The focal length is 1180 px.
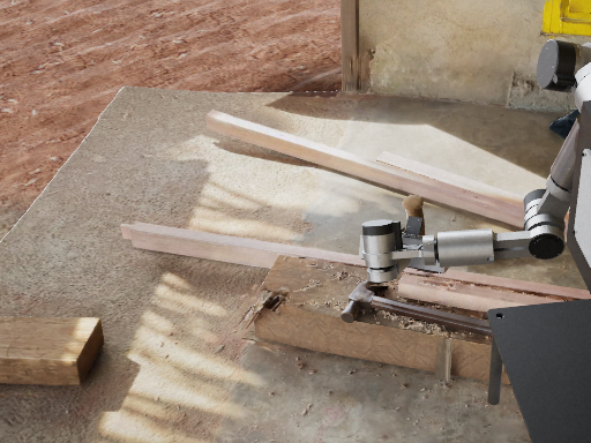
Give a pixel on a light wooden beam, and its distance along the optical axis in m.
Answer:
(444, 288), 2.207 m

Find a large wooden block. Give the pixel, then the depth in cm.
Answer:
[319, 302], 223.9 cm

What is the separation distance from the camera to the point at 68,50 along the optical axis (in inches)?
141.29

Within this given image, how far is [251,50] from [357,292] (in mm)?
1473

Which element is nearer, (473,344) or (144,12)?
(473,344)

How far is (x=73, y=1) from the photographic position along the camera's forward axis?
3863mm

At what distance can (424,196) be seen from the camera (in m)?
2.669

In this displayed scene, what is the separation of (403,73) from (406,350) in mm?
1037

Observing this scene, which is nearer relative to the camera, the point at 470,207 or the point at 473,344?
the point at 473,344

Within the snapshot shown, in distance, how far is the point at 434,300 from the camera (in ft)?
7.313

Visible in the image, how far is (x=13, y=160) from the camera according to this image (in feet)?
10.141

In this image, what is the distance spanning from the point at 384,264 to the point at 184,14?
1.979 metres

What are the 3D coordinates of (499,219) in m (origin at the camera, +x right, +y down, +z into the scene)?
(0.447, -0.004, 2.582)

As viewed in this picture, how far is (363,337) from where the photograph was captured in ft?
7.267

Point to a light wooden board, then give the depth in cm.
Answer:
(469,203), 260.6 cm

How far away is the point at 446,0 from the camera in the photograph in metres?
2.893

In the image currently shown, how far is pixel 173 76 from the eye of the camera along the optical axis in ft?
11.228

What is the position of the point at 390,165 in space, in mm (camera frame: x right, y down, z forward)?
(220, -129, 2721)

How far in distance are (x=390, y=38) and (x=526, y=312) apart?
1.310 m

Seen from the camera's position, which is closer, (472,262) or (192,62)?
(472,262)
